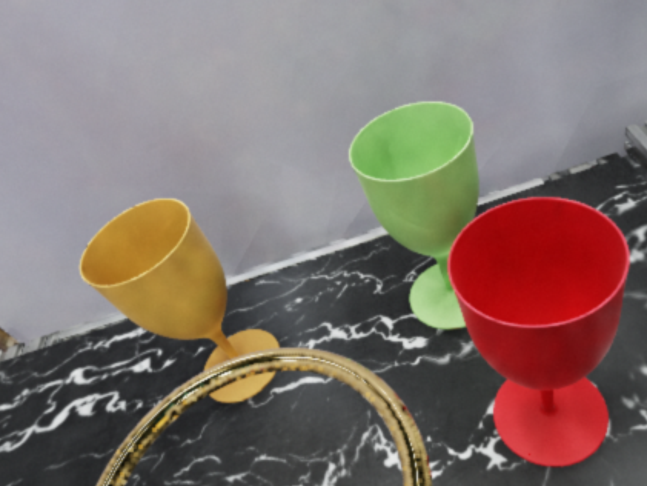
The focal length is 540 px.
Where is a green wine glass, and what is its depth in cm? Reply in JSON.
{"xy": [406, 191], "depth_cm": 33.5}
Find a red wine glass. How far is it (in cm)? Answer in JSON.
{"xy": [544, 320], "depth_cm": 33.4}
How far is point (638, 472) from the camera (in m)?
0.337
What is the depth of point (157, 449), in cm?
45.6
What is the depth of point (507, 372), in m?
0.280
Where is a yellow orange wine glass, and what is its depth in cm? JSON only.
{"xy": [119, 262], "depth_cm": 40.8}
